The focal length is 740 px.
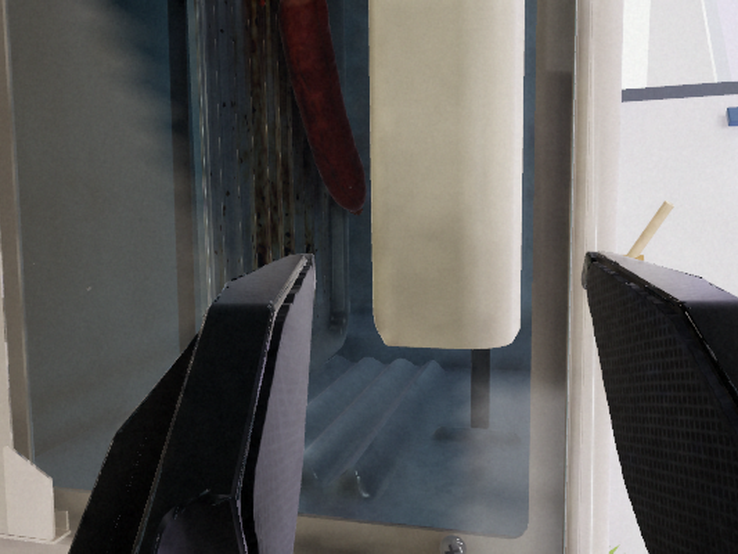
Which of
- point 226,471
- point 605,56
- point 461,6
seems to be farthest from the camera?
point 605,56

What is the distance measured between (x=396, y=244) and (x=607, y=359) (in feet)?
0.118

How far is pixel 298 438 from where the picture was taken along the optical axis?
0.296ft

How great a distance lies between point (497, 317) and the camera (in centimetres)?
11.6

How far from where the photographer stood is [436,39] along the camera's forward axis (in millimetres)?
110

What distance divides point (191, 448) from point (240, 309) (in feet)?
0.063

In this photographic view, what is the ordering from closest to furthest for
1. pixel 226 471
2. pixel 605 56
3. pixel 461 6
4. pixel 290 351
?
pixel 226 471 → pixel 290 351 → pixel 461 6 → pixel 605 56

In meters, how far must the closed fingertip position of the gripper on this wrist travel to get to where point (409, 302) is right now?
0.011

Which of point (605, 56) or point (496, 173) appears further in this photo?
point (605, 56)

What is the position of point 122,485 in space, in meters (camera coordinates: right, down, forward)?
(-0.023, 0.019, 0.067)

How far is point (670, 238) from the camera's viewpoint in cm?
90.7

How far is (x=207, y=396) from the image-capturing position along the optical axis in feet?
0.220

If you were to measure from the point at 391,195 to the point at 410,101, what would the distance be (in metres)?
0.015

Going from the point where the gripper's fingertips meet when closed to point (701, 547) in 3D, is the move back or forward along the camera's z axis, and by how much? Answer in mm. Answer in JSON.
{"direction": "back", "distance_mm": 38}

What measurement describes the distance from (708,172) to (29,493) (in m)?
0.959

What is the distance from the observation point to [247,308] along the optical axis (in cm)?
7.8

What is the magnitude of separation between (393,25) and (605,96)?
0.052 m

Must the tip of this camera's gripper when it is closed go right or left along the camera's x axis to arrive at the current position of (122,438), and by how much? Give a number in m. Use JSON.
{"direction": "left", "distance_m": 0.036}

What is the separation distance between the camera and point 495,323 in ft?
0.380

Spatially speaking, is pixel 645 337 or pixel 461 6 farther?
pixel 461 6

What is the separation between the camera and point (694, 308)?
0.252 ft

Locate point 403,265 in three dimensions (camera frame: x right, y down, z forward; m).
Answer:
(0.005, -0.002, 0.115)

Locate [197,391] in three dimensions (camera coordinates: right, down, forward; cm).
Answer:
(-1.6, 1.1, 6.8)

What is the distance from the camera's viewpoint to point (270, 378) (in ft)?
0.231

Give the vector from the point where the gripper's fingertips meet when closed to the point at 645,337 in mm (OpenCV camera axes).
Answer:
(20, 8, -25)

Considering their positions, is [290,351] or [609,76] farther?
[609,76]
